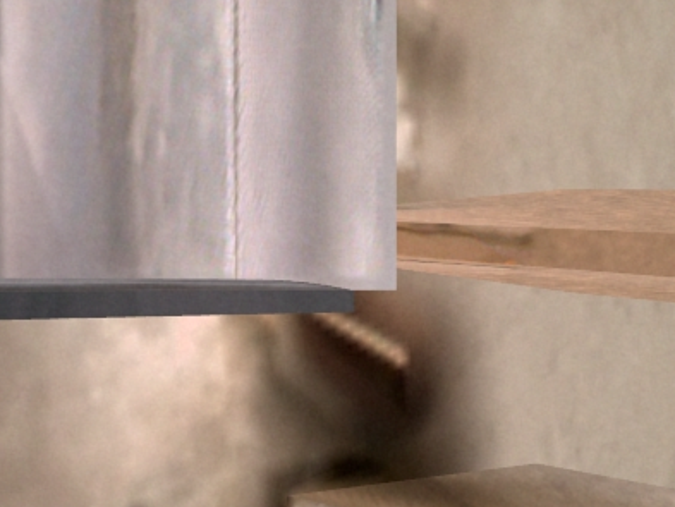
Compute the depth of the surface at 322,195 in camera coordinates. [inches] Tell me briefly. Somewhere near 11.7 inches.
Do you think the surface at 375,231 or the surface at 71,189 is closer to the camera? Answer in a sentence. It's the surface at 71,189.
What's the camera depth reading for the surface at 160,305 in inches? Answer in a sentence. It's about 6.9 inches away.
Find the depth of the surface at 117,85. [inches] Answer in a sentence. It's 9.8 inches away.
